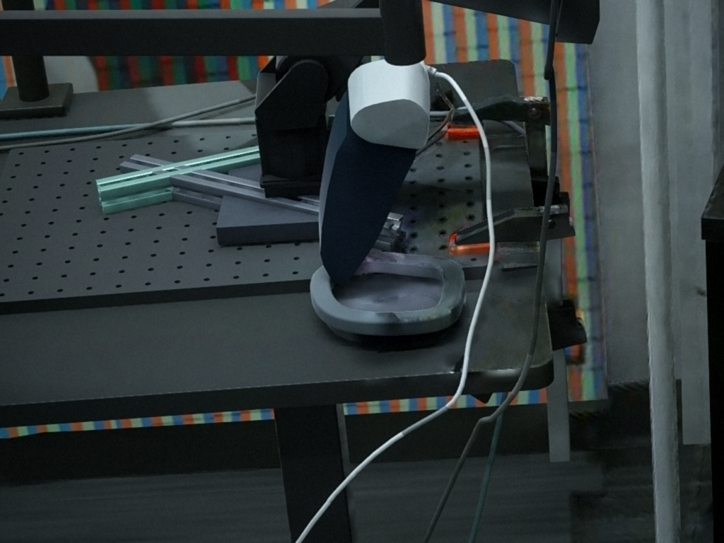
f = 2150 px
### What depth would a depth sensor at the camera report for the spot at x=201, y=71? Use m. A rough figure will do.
The camera is 2.8 metres from the spot at x=201, y=71.

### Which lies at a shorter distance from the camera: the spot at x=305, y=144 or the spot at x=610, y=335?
The spot at x=305, y=144 sits closer.

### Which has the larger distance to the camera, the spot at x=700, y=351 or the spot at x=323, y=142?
It's the spot at x=700, y=351.

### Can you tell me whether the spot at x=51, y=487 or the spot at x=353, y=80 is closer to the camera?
The spot at x=353, y=80 is closest.

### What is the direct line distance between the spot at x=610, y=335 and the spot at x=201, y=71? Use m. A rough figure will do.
About 0.7 metres, straight-line.

